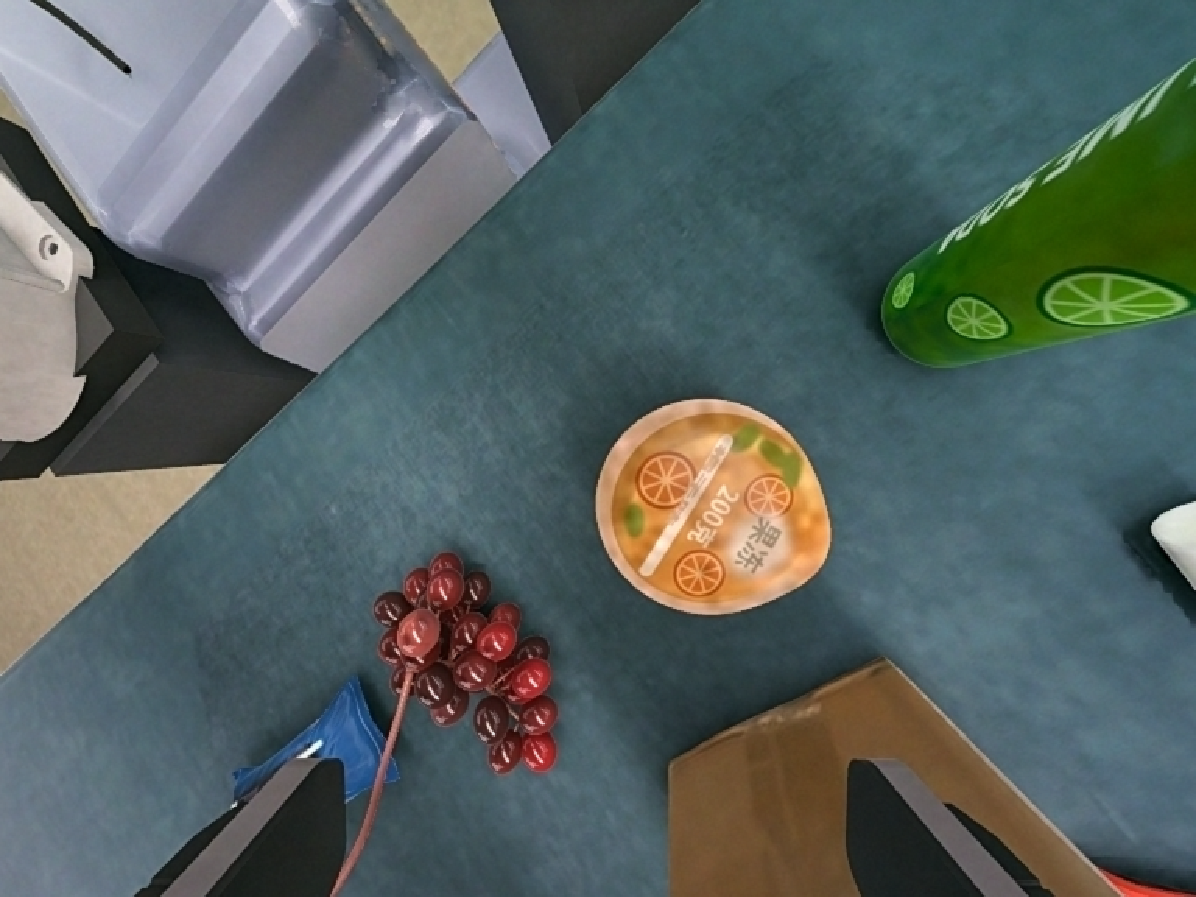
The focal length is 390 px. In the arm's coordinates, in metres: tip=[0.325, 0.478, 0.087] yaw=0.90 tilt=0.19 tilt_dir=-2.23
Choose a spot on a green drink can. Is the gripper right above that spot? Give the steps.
Green drink can: at (1117, 245)
Spot straight below the gripper: (639, 576)
Offset right in the image ~ 0.115 m
Offset up in the image ~ 0.106 m
Image right, in the arm's axes = (cos(yaw), sin(yaw)) = (cos(0.90), sin(0.90)) = (0.622, 0.783)
Image up, in the arm's axes = (-sin(yaw), cos(yaw)) = (-0.783, 0.622)
Move = offset right * image right + offset up * image up = 0.115 * (0.622, 0.783) + 0.106 * (-0.783, 0.622) = (-0.011, 0.156) m
Target = tip + move = (0.325, 0.478) + (-0.011, 0.156) = (0.314, 0.634) m
Length of the move = sqrt((-0.011)**2 + 0.156**2) = 0.156 m
Lined up (within 0.02 m)? 0.156 >= 0.02, so no
